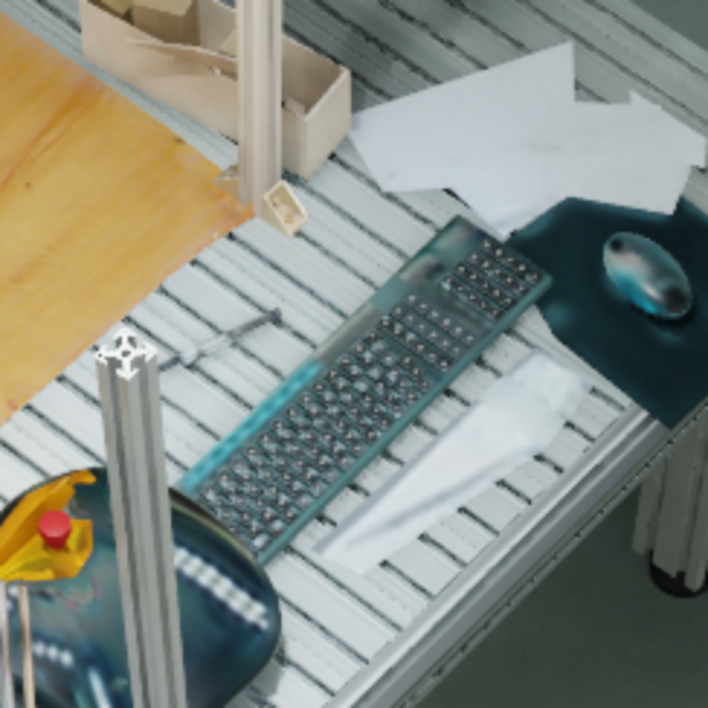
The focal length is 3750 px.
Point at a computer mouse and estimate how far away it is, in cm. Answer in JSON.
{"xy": [634, 256], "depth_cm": 348.9}
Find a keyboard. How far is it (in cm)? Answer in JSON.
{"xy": [451, 294], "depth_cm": 348.5}
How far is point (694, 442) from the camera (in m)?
3.950
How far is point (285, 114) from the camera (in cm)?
351.4
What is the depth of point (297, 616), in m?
3.333
